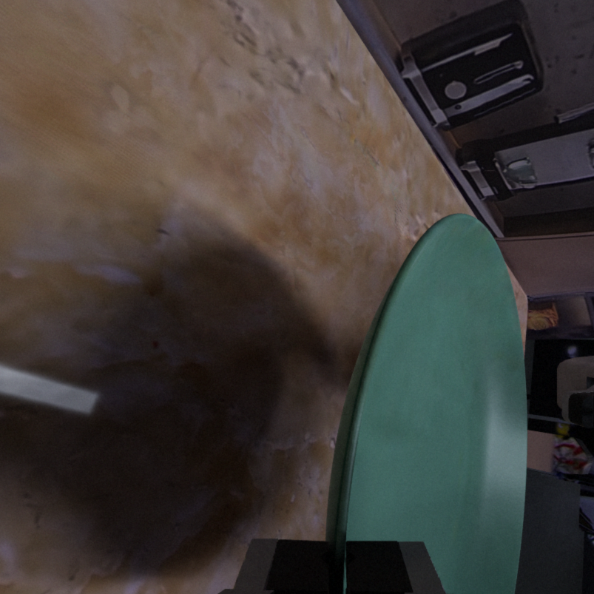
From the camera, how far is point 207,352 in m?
0.23

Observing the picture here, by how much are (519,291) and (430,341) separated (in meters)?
0.65

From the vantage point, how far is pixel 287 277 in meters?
0.28

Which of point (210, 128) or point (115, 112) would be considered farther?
point (210, 128)

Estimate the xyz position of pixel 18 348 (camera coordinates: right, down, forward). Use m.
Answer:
(-0.111, 0.021, 0.170)

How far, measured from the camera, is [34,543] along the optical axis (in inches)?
6.74

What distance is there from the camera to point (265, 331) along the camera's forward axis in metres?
0.27

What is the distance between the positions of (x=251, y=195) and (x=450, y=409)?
0.565 feet

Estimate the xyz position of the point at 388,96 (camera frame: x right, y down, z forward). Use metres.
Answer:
(0.088, -0.190, 0.389)

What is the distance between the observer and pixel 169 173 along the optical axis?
221 mm

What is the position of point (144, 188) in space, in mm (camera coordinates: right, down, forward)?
(-76, -54, 211)

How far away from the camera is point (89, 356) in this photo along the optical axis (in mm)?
189

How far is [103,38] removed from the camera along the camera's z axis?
0.654ft

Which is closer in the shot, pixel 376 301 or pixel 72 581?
pixel 72 581

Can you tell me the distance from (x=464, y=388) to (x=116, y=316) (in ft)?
0.55

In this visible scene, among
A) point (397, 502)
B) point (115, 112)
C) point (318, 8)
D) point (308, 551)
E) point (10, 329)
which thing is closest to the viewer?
point (308, 551)

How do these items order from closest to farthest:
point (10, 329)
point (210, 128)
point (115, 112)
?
point (10, 329) → point (115, 112) → point (210, 128)

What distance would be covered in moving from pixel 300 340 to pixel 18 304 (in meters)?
0.17

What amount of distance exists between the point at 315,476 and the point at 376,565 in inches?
9.70

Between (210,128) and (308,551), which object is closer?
(308,551)

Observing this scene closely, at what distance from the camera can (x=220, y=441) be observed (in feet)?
0.78

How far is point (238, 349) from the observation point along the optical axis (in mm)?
250

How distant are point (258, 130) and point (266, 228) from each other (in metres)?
0.06
